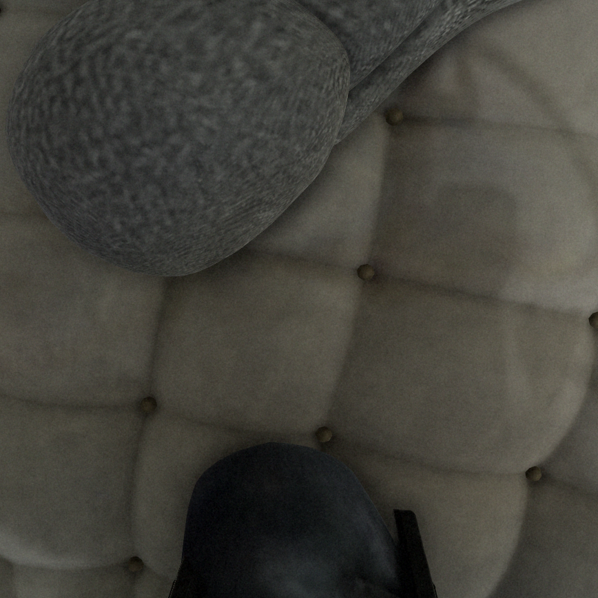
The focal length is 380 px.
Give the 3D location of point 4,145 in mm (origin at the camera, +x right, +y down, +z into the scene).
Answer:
(-91, -48, 122)

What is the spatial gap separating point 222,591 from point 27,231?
120 millimetres

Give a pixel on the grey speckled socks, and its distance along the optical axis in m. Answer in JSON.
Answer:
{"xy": [146, 77], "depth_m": 0.070}

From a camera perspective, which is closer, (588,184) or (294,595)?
(294,595)

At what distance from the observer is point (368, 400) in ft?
0.435

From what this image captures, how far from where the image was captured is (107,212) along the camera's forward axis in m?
0.080

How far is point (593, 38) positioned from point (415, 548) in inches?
6.06

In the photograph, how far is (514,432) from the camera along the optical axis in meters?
0.129

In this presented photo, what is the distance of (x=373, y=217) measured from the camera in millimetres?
124

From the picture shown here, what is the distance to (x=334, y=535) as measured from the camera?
9.6cm

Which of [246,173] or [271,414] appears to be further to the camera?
[271,414]

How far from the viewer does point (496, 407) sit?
0.125 m

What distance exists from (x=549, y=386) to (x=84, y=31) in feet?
0.518

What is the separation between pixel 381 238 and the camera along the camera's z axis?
0.126 meters

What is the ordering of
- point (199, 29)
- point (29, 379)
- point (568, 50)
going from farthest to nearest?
point (29, 379) → point (568, 50) → point (199, 29)

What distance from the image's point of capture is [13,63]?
4.67 inches

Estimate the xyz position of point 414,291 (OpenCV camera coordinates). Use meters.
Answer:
(0.039, -0.003, 0.129)

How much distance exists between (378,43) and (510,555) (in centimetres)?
17.5
